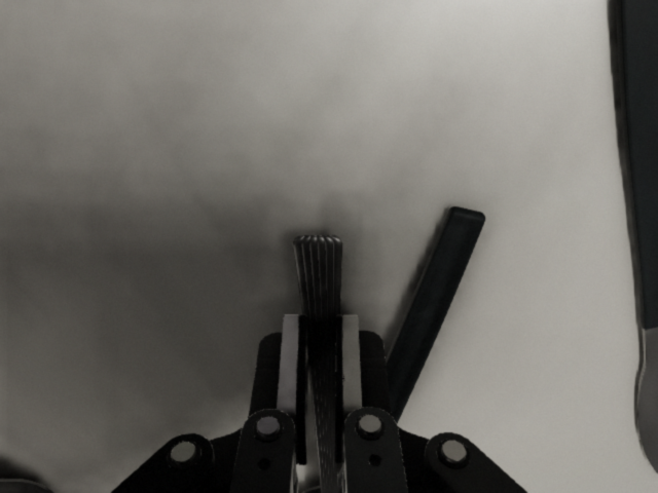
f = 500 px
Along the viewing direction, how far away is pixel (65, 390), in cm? 18.3
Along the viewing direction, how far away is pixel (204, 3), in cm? 11.5
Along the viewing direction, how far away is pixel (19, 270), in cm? 15.5
